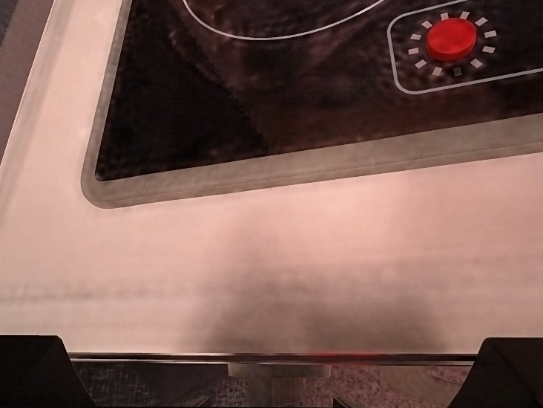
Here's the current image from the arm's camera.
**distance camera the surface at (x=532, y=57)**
9.6 cm from the camera.

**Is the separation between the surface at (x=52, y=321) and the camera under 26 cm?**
Yep

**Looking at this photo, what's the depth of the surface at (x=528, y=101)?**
Somewhere near 9.2 cm.

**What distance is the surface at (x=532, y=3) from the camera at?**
Its depth is about 10.1 cm.

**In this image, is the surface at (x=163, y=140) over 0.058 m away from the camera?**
Yep

